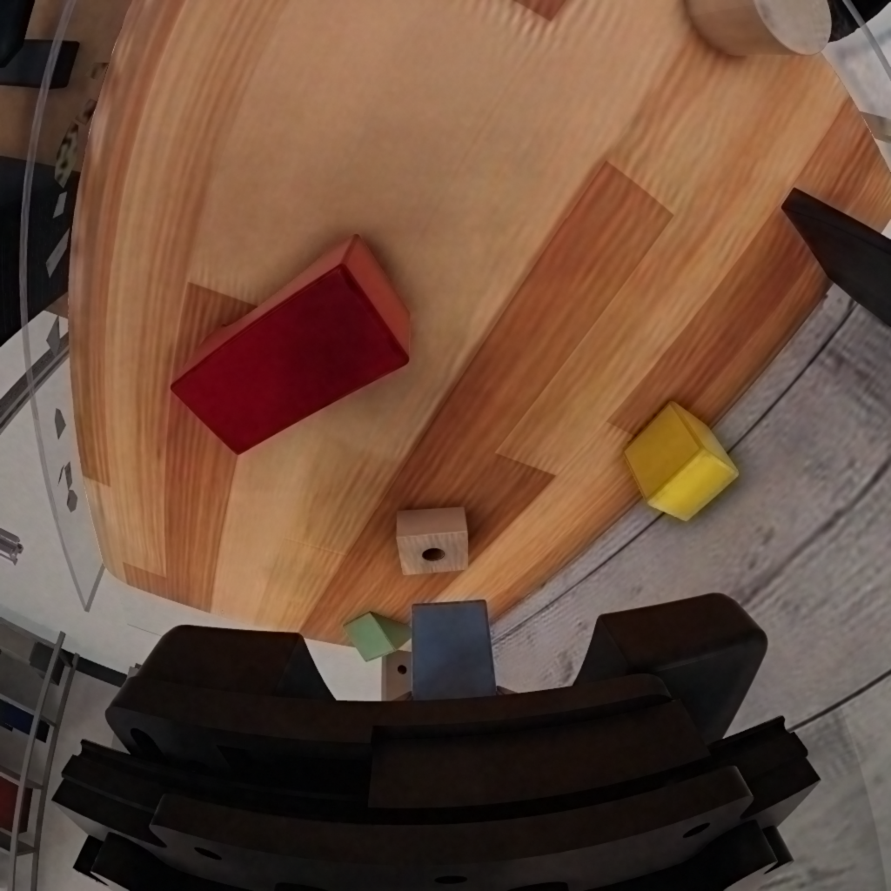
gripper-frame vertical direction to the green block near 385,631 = down
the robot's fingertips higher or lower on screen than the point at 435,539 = lower
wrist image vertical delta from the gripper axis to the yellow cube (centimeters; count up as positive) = 9
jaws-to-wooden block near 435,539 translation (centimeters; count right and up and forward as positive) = 0, 4, 5
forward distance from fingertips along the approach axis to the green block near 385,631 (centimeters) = 9
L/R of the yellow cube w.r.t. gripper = right
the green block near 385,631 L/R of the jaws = left
